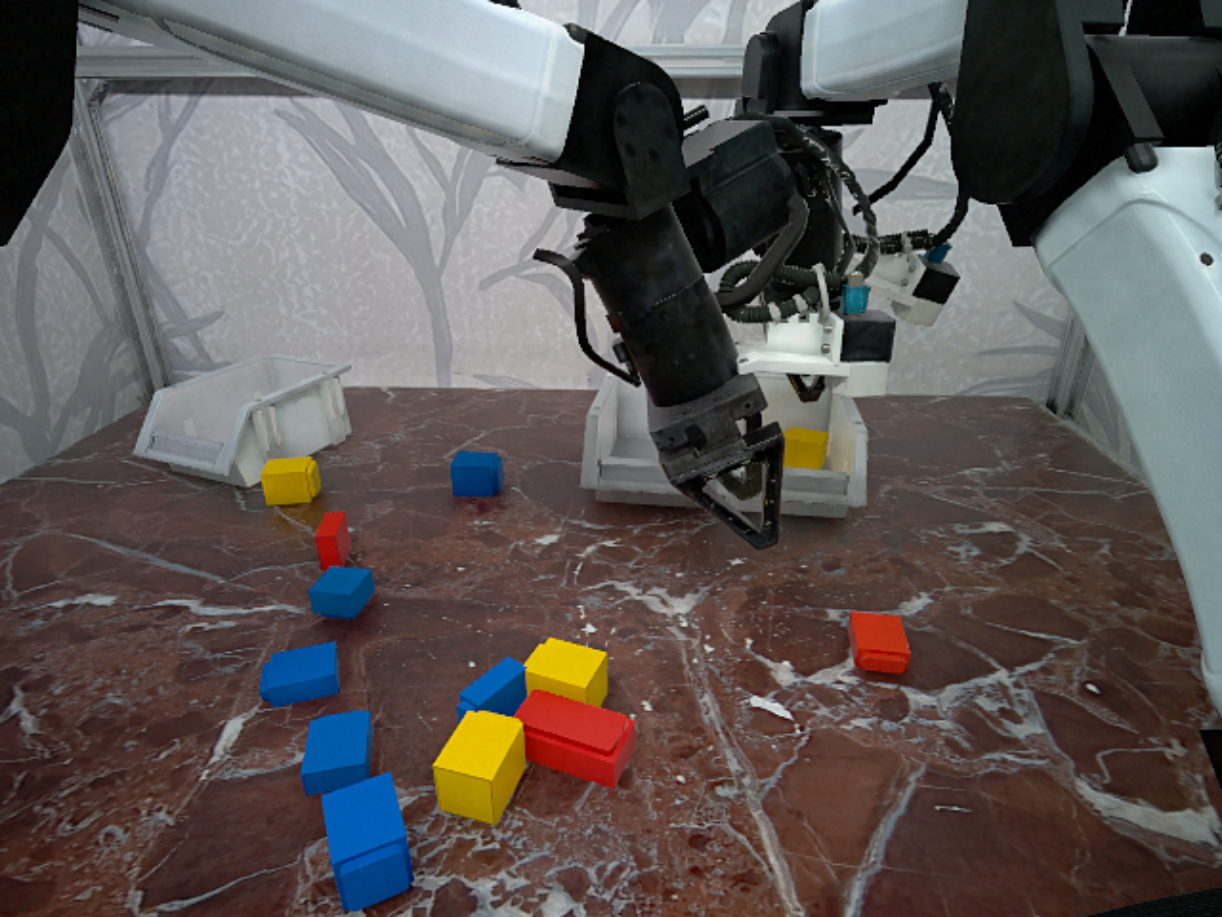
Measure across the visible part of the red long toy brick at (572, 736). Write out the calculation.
Actual size ≈ 3.7 cm
Endpoints: (560, 771), (584, 703)
Size in the image = √((584 − 560)² + (771 − 703)²) = 72 px
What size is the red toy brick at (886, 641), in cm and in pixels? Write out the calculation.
Actual size ≈ 3.5 cm
Endpoints: (850, 641), (906, 641)
Size in the image = 906 − 850 = 56 px
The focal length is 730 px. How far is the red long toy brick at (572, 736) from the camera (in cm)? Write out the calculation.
Distance from the camera = focal length × actual size ÷ size in the image = 730 × 3.7 ÷ 72 = 37.5 cm
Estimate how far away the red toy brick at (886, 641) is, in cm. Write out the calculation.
Distance from the camera = focal length × actual size ÷ size in the image = 730 × 3.5 ÷ 56 = 45.6 cm
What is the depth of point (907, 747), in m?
0.41
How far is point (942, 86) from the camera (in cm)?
49.0
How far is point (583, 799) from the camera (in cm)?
37.5
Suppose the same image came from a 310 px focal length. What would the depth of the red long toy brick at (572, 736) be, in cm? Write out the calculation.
Distance from the camera = focal length × actual size ÷ size in the image = 310 × 3.7 ÷ 72 = 15.9 cm
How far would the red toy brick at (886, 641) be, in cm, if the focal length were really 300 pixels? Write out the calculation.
Distance from the camera = focal length × actual size ÷ size in the image = 300 × 3.5 ÷ 56 = 18.8 cm
